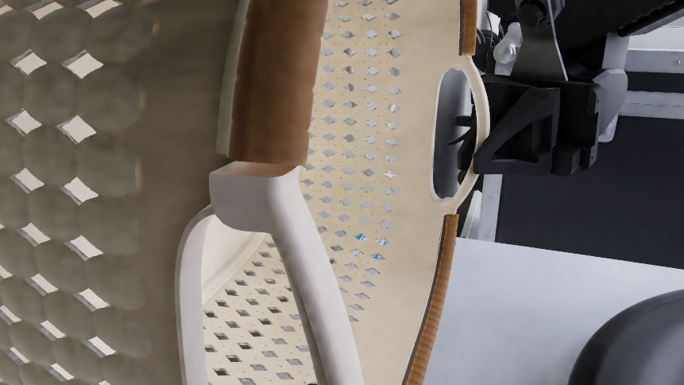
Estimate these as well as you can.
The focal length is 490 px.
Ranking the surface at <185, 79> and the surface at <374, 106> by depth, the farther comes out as the surface at <374, 106>.
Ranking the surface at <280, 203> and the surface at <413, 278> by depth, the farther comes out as the surface at <413, 278>.
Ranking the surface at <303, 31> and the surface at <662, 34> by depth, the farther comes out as the surface at <662, 34>.
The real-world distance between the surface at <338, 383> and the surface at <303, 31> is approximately 5.5 centimeters.
